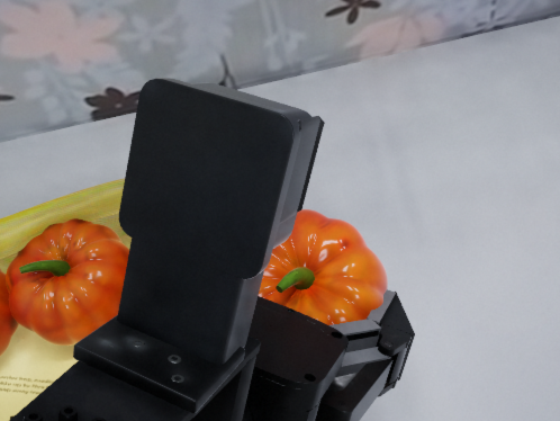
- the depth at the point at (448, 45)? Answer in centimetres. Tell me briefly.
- The range from the camera to the point at (448, 45) is 55.9 cm.
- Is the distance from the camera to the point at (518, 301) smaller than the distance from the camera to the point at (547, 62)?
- Yes
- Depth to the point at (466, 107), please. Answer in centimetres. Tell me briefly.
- Along the camera's viewing axis, the point at (466, 107) is 52.9 cm out.
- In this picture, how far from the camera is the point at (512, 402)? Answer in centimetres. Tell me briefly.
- The camera sees the point at (512, 402) at a depth of 42.5 cm.
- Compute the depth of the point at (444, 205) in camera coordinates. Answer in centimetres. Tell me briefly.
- The point at (444, 205) lies at roughly 49.2 cm from the camera.
